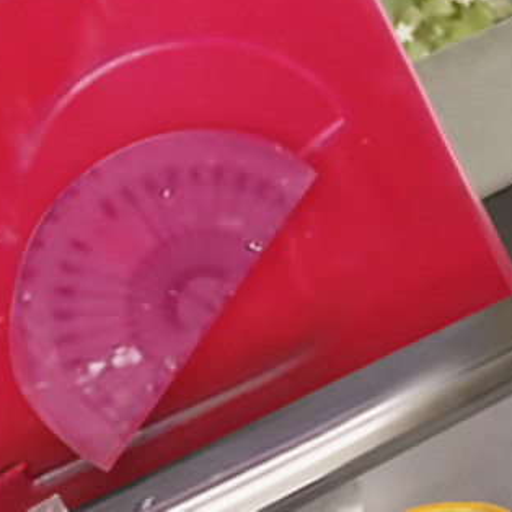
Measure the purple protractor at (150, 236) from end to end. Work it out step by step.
True size ≈ 9.3 cm
Edge pixels: (31, 406), (226, 130)
Apparent size = sqrt((226 - 31)^2 + (406 - 130)^2) = 338 px
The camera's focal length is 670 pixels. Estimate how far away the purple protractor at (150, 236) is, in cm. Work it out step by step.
Depth = focal length * true size / apparent size = 670 * 9.3 / 338 = 18.4 cm
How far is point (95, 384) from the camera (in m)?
0.18
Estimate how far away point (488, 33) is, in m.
0.60
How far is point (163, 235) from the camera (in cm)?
19.2
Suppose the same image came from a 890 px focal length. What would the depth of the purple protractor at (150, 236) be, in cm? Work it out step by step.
Depth = focal length * true size / apparent size = 890 * 9.3 / 338 = 24.5 cm
